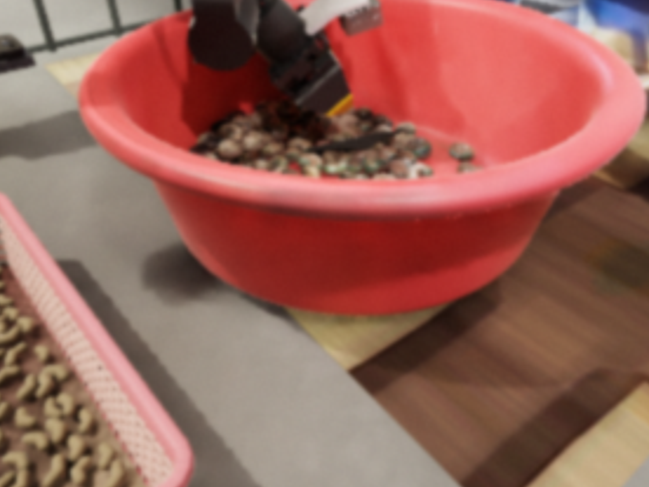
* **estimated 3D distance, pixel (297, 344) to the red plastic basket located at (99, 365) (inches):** 5.8
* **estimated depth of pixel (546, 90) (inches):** 21.9
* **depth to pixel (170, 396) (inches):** 16.2
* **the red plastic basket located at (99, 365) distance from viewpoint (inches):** 14.0
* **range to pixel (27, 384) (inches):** 15.3
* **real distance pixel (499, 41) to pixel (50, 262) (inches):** 19.0
